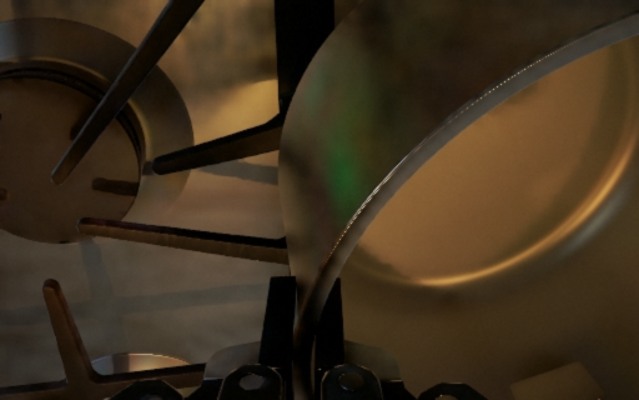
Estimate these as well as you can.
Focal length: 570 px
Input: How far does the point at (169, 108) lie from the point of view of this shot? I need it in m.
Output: ~0.31 metres
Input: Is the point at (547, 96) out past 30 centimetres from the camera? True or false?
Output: false
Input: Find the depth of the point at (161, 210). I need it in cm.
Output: ~34 centimetres
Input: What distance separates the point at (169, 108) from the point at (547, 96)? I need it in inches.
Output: ~7 inches
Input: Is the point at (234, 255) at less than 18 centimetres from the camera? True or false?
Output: false
